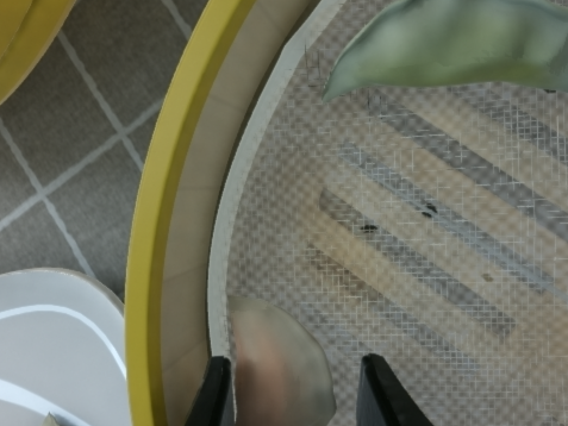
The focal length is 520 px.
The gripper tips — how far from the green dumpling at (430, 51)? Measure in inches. 3.1 inches.
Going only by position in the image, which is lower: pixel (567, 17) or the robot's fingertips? The robot's fingertips.
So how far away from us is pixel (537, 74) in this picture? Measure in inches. 4.2 inches.
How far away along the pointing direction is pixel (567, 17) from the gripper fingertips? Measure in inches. 0.7 inches.
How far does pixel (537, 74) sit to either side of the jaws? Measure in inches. Right 1.9 inches.
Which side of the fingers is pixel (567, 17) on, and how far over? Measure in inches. Right 1.9 inches.
